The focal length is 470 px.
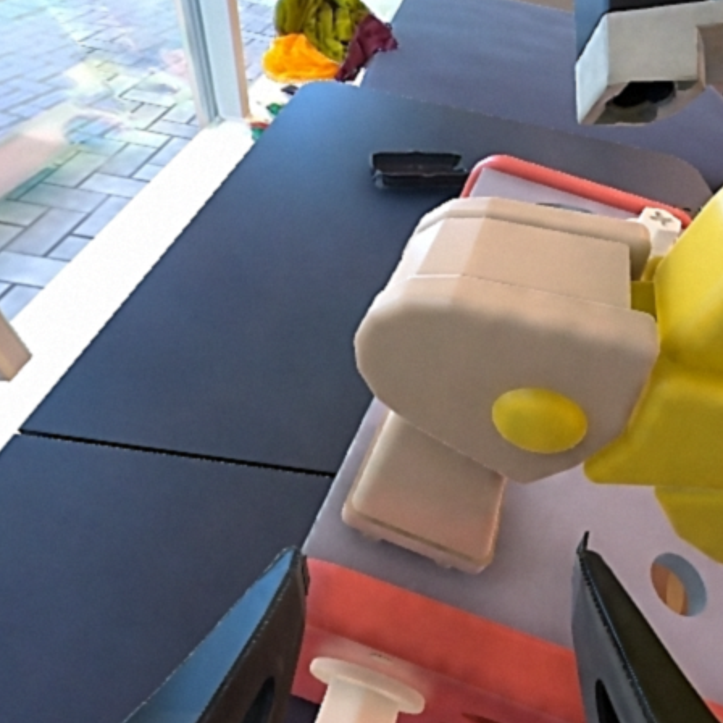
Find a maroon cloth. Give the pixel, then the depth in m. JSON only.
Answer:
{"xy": [355, 58], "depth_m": 1.489}

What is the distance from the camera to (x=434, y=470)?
0.099 m

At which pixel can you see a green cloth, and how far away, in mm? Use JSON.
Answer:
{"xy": [321, 15], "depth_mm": 1473}

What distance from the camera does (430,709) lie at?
5.89 inches

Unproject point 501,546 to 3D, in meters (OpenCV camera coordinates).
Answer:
(0.039, 0.048, 0.127)

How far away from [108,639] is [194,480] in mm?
78

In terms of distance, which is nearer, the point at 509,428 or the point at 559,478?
the point at 509,428

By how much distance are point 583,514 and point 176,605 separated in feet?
0.696

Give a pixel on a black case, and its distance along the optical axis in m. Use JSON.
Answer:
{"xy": [410, 162], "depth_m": 0.522}

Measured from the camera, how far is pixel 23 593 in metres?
0.271

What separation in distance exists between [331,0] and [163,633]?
1.807 m

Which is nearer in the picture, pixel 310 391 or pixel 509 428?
pixel 509 428

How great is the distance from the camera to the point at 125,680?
249 mm

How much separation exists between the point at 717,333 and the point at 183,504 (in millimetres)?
291

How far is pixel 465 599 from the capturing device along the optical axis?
4.72 inches

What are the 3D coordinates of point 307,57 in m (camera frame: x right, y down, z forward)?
(-0.154, -0.978, 1.473)

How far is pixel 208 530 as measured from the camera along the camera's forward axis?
0.943 ft

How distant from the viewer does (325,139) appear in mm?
566

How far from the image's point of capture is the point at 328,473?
30.9cm

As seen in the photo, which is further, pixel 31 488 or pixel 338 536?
pixel 31 488
